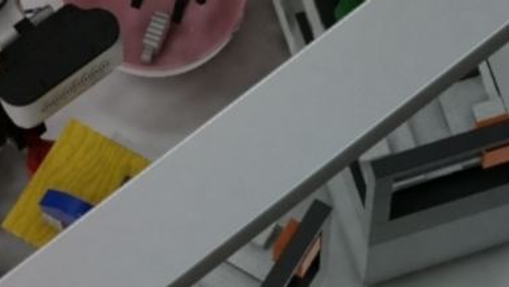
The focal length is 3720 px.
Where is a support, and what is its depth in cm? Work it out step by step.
Pixel: (157, 21)
Edges: (145, 62), (164, 13)
Apparent size = √((164 − 145)² + (62 − 13)²) = 53 px
Physical size ≈ 4.1 cm
Distance from the camera = focal length × physical size / apparent size = 3720 × 4.1 / 53 = 287.8 cm
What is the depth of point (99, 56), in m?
2.54
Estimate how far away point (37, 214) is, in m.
2.67
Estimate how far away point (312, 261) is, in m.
2.68
